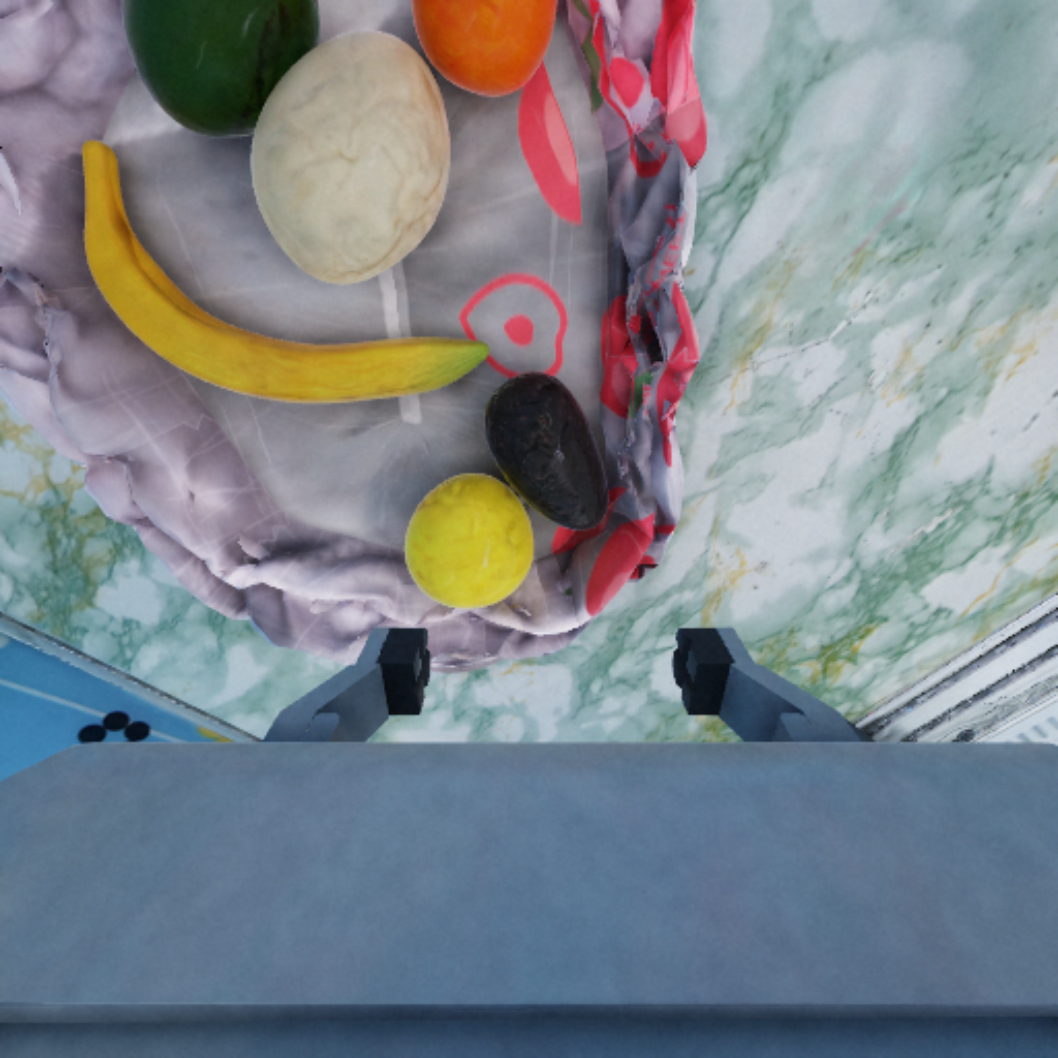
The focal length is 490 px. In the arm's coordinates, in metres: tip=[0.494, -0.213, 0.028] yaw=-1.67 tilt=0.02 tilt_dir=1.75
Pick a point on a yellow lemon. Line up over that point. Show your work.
Yellow lemon: at (447, 558)
Going straight down, the gripper lands at: (547, 497)
Error right in the image ≈ -0.049 m
Error up in the image ≈ -0.027 m
Image right, in the arm's axes = (cos(yaw), sin(yaw)) = (cos(-1.67), sin(-1.67)) = (-0.099, -0.995)
Image up, in the arm's axes = (-sin(yaw), cos(yaw)) = (0.995, -0.099)
Move = error right × image right + error up × image up = -0.049 × (-0.099, -0.995) + (-0.027) × (0.995, -0.099) = (-0.022, 0.051) m
Goal = tip + move = (0.494, -0.213) + (-0.022, 0.051) = (0.472, -0.162) m
Distance to move = √((-0.022)² + 0.051²) = 0.056 m
Already lined up (within 0.02 m)? 0.056 ≥ 0.02, so no
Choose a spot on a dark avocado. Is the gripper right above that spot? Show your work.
Dark avocado: at (538, 463)
Going straight down, the gripper lands at: (547, 497)
Error right in the image ≈ -0.005 m
Error up in the image ≈ 0.019 m
Image right, in the arm's axes = (cos(yaw), sin(yaw)) = (cos(-1.67), sin(-1.67)) = (-0.099, -0.995)
Image up, in the arm's axes = (-sin(yaw), cos(yaw)) = (0.995, -0.099)
Move = error right × image right + error up × image up = -0.005 × (-0.099, -0.995) + 0.019 × (0.995, -0.099) = (0.019, 0.003) m
Goal = tip + move = (0.494, -0.213) + (0.019, 0.003) = (0.513, -0.210) m
Distance to move = √(0.019² + 0.003²) = 0.019 m
Lined up (within 0.02 m)? 0.019 < 0.02, so yes
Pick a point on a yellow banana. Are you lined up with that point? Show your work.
Yellow banana: at (180, 335)
Going straight down, the gripper lands at: (547, 497)
Error right in the image ≈ -0.171 m
Error up in the image ≈ 0.072 m
Image right, in the arm's axes = (cos(yaw), sin(yaw)) = (cos(-1.67), sin(-1.67)) = (-0.099, -0.995)
Image up, in the arm's axes = (-sin(yaw), cos(yaw)) = (0.995, -0.099)
Move = error right × image right + error up × image up = -0.171 × (-0.099, -0.995) + 0.072 × (0.995, -0.099) = (0.089, 0.163) m
Goal = tip + move = (0.494, -0.213) + (0.089, 0.163) = (0.583, -0.050) m
Distance to move = √(0.089² + 0.163²) = 0.186 m
Lined up (within 0.02 m)? 0.186 ≥ 0.02, so no
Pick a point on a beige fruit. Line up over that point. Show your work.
Beige fruit: at (346, 106)
Going straight down, the gripper lands at: (547, 497)
Error right in the image ≈ -0.070 m
Error up in the image ≈ 0.148 m
Image right, in the arm's axes = (cos(yaw), sin(yaw)) = (cos(-1.67), sin(-1.67)) = (-0.099, -0.995)
Image up, in the arm's axes = (-sin(yaw), cos(yaw)) = (0.995, -0.099)
Move = error right × image right + error up × image up = -0.070 × (-0.099, -0.995) + 0.148 × (0.995, -0.099) = (0.154, 0.055) m
Goal = tip + move = (0.494, -0.213) + (0.154, 0.055) = (0.648, -0.158) m
Distance to move = √(0.154² + 0.055²) = 0.164 m
Already lined up (within 0.02 m)? 0.164 ≥ 0.02, so no
